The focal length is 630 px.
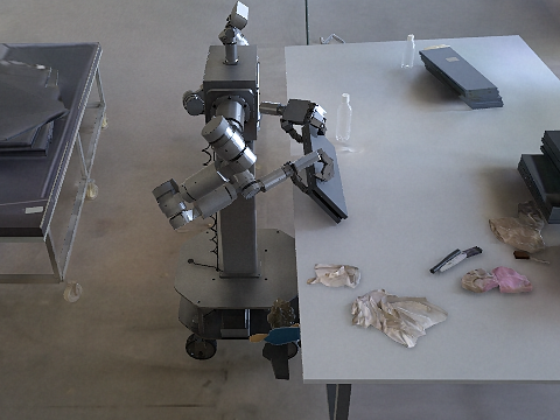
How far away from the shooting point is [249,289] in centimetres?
256.2

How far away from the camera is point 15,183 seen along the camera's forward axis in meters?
2.99

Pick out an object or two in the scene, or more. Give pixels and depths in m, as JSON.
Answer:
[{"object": "crumpled brown rag", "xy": [524, 225], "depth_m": 2.237}, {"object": "small folded beige cloth", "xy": [351, 277], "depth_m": 2.018}, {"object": "clear water bottle", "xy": [343, 131], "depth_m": 2.703}, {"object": "metal trolley", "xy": [7, 278], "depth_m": 2.979}, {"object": "large crumpled beige cloth", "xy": [393, 310], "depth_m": 1.879}]

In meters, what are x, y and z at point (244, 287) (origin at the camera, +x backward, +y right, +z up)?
(-2.573, -0.147, -0.320)

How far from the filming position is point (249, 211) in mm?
2439

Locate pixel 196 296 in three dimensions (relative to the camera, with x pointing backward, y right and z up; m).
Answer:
(-2.525, -0.338, -0.353)

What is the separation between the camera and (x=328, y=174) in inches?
87.11

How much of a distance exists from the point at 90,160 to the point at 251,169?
6.186ft

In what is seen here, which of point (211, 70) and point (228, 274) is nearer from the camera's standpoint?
point (211, 70)

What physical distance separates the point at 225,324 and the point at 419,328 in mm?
953

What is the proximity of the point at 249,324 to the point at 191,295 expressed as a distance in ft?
0.95

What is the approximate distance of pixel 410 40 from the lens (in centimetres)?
330.5

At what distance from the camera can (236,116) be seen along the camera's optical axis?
1.94m

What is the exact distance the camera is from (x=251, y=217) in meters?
2.46

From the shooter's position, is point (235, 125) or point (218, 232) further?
point (218, 232)

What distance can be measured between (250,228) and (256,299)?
0.951 feet

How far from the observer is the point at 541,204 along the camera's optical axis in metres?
2.32

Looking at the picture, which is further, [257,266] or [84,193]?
[84,193]
